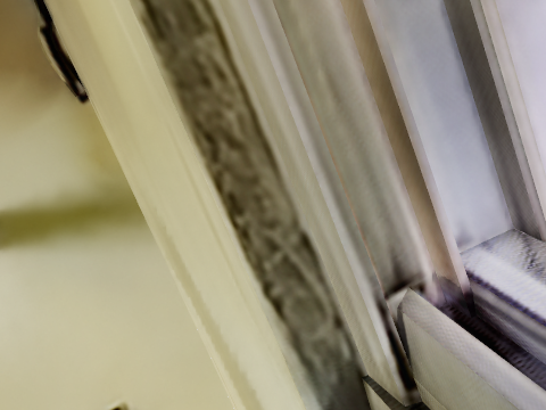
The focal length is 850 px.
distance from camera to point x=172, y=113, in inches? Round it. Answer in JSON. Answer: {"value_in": 11}
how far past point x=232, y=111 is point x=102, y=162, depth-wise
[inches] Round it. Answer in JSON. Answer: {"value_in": 39}
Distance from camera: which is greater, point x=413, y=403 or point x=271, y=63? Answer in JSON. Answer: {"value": "point x=413, y=403"}
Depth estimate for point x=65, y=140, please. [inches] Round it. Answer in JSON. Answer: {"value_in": 48}
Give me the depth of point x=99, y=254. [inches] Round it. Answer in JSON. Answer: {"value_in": 50}
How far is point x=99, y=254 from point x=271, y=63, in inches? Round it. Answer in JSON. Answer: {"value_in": 42}
